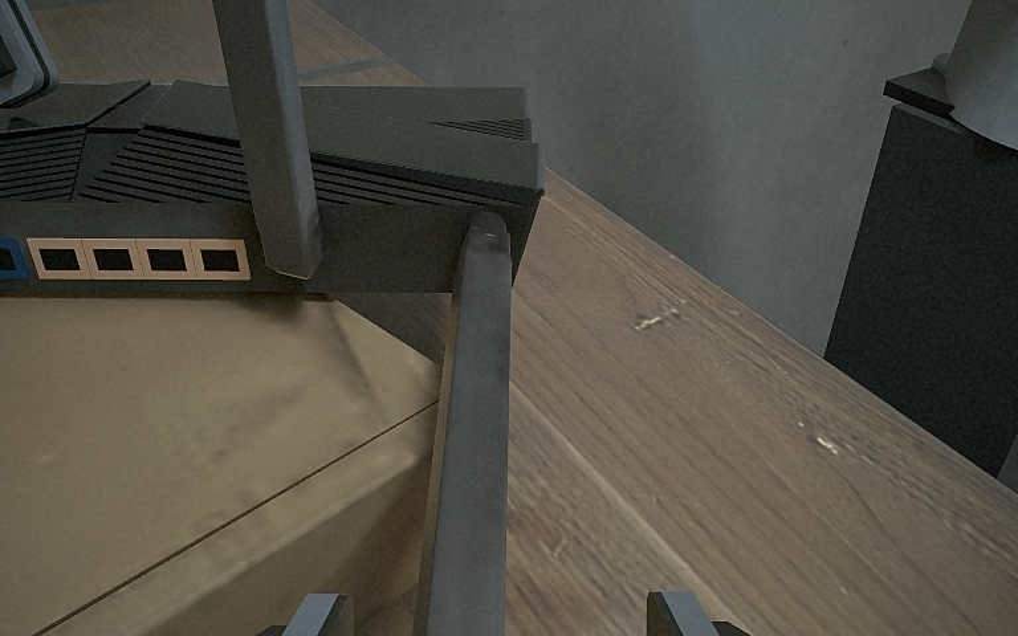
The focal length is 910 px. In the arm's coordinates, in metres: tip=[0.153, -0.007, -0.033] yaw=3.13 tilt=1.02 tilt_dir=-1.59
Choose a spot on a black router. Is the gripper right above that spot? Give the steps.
Black router: pixel (153, 179)
Going straight down, the gripper lands: below the image
Gap right in the image ≈ -0.098 m
Gap up in the image ≈ 0.147 m
Image right, in the arm's axes = (cos(yaw), sin(yaw)) = (cos(3.13), sin(3.13)) = (-1.000, 0.012)
Image up, in the arm's axes = (-sin(yaw), cos(yaw)) = (-0.012, -1.000)
Move = gap right * image right + gap up * image up = -0.098 * (-1.000, 0.012) + 0.147 * (-0.012, -1.000) = (0.096, -0.148) m
Target = tip + move = (0.153, -0.007) + (0.096, -0.148) = (0.249, -0.155) m
Distance to move = sqrt(0.096^2 + (-0.148)^2) = 0.176 m
Lined up (within 0.02 m)? 0.176 >= 0.02, so no
